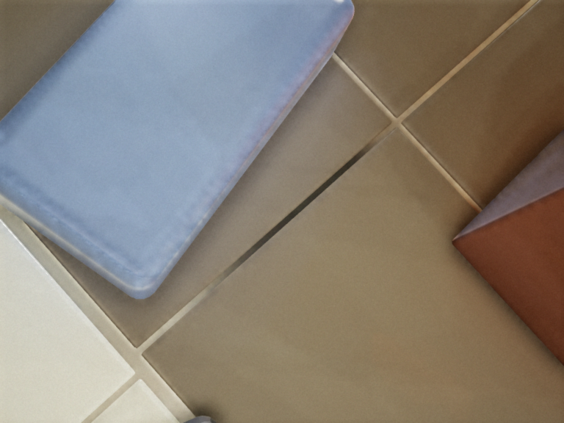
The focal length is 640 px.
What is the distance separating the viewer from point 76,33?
28.3 centimetres

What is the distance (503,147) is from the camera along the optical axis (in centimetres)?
31.2

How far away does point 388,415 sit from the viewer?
0.267 metres

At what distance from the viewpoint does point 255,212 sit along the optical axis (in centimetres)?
27.8

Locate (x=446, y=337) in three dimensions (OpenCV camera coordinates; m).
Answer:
(0.073, 0.055, 0.281)

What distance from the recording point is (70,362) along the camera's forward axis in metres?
0.248

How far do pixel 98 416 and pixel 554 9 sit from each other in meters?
0.301

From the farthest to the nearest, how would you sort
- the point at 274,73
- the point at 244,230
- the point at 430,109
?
the point at 430,109, the point at 244,230, the point at 274,73

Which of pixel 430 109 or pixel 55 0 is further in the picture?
pixel 430 109

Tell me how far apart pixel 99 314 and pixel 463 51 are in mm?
215

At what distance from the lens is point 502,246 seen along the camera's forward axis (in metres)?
0.261

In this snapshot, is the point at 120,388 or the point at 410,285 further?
the point at 410,285

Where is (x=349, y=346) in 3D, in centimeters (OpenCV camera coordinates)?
(2.9, 5.7, 27.1)

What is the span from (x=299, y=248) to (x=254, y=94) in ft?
0.238

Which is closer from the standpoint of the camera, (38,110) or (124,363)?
(38,110)

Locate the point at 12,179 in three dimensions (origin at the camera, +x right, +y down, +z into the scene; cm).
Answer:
(-9.2, -1.1, 21.7)

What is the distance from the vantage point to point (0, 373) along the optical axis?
242 millimetres

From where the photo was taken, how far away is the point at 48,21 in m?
0.282

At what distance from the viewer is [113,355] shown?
25.2cm

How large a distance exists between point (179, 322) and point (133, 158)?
73 mm

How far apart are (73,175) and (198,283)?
7.2cm

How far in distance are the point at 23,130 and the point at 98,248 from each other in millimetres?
49

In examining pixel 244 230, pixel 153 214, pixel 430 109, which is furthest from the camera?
pixel 430 109
